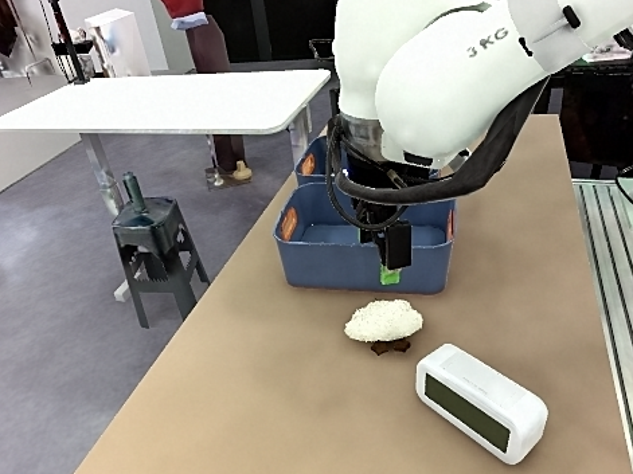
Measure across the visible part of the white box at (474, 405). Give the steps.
True span ≈ 8.1 cm
Edges: (458, 428), (499, 373)
Span in pixels = √((499 − 458)² + (428 − 373)²) = 69 px
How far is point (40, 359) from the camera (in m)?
2.093
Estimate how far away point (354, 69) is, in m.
0.472
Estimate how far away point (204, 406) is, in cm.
64.1
